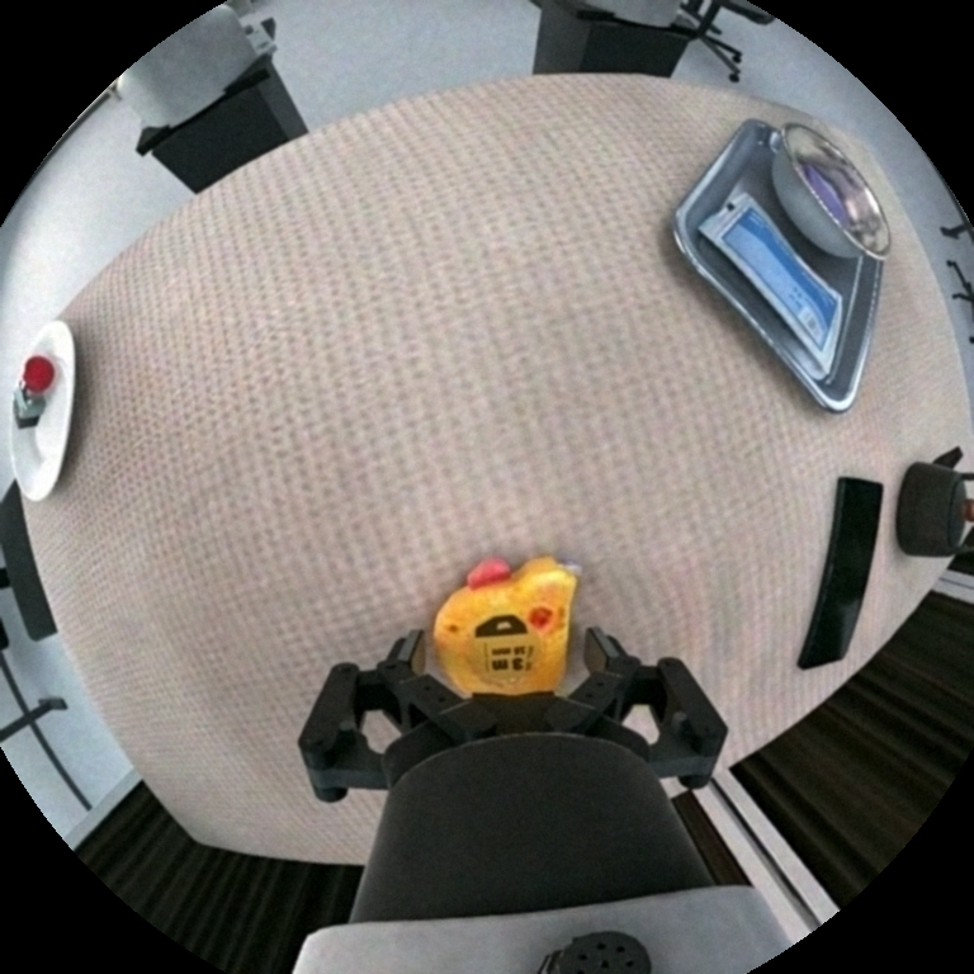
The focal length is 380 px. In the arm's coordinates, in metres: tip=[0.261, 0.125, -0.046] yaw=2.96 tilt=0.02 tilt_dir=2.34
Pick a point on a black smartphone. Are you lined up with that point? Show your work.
Black smartphone: at (833, 636)
Spot straight below the gripper: (504, 631)
Offset right in the image ≈ 0.280 m
Offset up in the image ≈ -0.041 m
Image right, in the arm's axes = (cos(yaw), sin(yaw)) = (cos(2.96), sin(2.96)) = (-0.984, 0.181)
Image up, in the arm's axes = (-sin(yaw), cos(yaw)) = (-0.181, -0.984)
Move = offset right · image right + offset up · image up = 0.280 · (-0.984, 0.181) + (-0.041) · (-0.181, -0.984) = (-0.268, 0.091) m
Goal = tip + move = (0.261, 0.125) + (-0.268, 0.091) = (-0.007, 0.216) m
Length of the move = √((-0.268)² + 0.091²) = 0.283 m
Lined up (within 0.02 m)? 0.283 ≥ 0.02, so no
